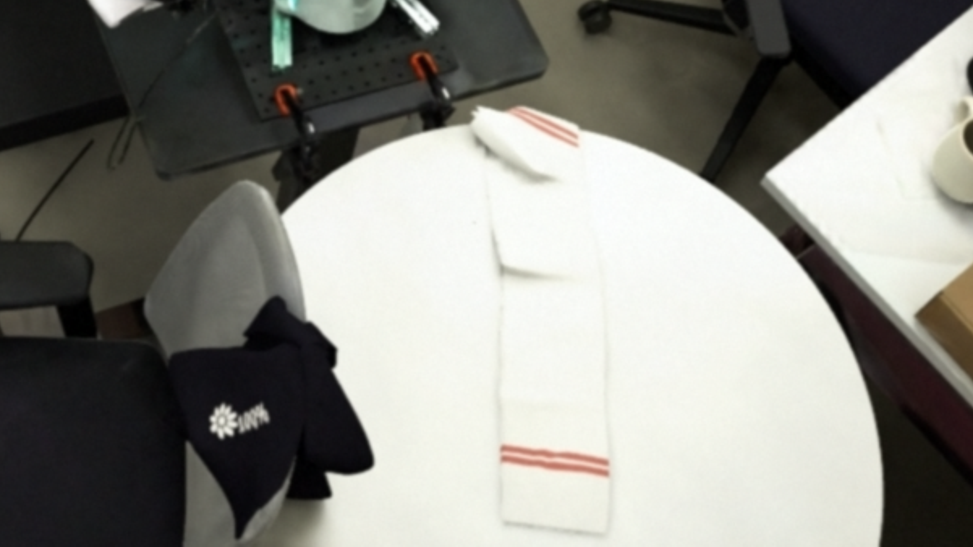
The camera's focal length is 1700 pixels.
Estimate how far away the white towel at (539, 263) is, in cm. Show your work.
True size ~ 59.9 cm
Endpoints: (528, 108), (560, 528)
Size in pixels = sqrt((560 - 528)**2 + (528 - 108)**2) = 421 px
Distance from the camera = focal length * true size / size in pixels = 1700 * 59.9 / 421 = 241.9 cm
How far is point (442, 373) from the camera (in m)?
2.240
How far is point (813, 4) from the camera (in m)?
2.990
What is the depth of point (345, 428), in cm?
181.4
